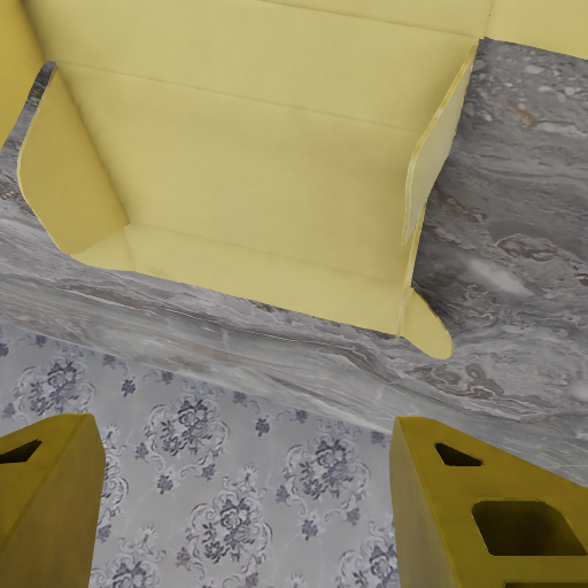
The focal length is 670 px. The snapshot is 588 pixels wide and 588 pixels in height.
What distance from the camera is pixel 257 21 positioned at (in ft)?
0.655

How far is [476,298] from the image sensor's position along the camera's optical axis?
0.303 meters

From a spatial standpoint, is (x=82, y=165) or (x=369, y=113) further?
(x=82, y=165)

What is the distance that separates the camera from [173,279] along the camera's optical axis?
35.8cm

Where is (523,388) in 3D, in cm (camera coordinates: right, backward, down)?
(12.6, -37.1, 5.2)

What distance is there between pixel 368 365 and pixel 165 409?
0.212 metres

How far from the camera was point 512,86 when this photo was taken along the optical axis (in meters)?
0.196

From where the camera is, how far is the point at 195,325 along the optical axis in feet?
1.415

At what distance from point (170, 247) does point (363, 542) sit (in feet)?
0.942

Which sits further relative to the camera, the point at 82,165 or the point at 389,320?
the point at 389,320

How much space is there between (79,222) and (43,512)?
226mm

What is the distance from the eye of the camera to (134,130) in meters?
0.262

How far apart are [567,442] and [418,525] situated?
0.374 m

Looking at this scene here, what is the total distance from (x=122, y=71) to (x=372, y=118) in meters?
0.089

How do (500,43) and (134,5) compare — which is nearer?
(500,43)

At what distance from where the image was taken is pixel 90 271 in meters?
0.406

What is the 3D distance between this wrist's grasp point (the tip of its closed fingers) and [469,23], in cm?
13.1

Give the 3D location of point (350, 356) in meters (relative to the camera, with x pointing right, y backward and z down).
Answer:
(0.034, -0.402, 0.037)

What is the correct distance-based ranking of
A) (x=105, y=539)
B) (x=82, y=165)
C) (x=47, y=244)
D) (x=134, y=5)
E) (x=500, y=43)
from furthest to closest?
(x=105, y=539), (x=47, y=244), (x=82, y=165), (x=134, y=5), (x=500, y=43)

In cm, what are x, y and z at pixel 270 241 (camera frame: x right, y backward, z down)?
(-1.1, -30.7, -2.4)

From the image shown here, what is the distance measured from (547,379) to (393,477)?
0.906 ft

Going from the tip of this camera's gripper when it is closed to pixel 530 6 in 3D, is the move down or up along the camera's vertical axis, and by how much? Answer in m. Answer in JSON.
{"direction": "up", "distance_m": 0.093}

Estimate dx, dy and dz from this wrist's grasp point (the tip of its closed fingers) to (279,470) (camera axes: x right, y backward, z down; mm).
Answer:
(-4, -421, 116)

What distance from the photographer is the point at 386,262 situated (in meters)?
0.294

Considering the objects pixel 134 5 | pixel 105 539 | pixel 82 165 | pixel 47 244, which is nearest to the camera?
pixel 134 5

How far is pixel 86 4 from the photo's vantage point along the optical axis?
21.3 centimetres

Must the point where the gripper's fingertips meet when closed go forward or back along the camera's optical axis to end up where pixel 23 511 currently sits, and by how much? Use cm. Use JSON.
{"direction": "back", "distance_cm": 2.7}
